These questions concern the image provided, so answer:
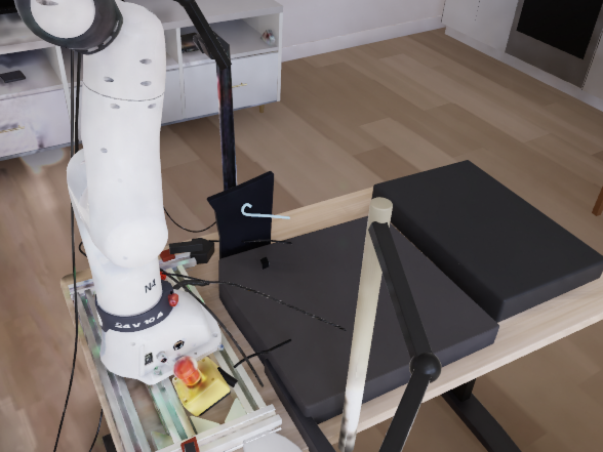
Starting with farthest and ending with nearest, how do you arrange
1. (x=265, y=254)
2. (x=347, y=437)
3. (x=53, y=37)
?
1. (x=265, y=254)
2. (x=347, y=437)
3. (x=53, y=37)

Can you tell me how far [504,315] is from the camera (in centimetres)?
131.9

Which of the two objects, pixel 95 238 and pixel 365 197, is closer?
pixel 95 238

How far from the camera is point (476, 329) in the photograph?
1.239 metres

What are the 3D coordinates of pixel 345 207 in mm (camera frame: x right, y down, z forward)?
(113, -48, 1629)

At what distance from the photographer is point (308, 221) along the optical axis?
157.5 cm

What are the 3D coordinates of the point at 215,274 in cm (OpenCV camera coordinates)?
(-19.2, 10.8, 141.0)

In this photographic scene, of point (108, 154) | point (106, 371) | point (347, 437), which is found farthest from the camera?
point (106, 371)

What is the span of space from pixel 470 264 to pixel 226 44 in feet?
2.343

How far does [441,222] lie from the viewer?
4.898 ft

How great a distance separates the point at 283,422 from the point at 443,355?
331mm

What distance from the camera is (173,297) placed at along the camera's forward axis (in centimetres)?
110.1

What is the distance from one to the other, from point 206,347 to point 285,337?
149 mm

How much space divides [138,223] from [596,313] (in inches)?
39.65

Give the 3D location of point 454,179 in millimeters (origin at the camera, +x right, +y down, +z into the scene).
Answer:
(403, -121, 1653)

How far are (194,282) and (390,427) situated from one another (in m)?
0.756

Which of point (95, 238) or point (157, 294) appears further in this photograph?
point (157, 294)

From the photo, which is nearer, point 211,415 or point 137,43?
point 137,43

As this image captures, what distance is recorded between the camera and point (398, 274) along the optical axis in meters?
0.747

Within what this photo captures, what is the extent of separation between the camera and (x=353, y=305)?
127.1 centimetres

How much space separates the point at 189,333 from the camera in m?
1.140

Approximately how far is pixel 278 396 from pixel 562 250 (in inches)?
29.21

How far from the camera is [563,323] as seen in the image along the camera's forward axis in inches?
52.37
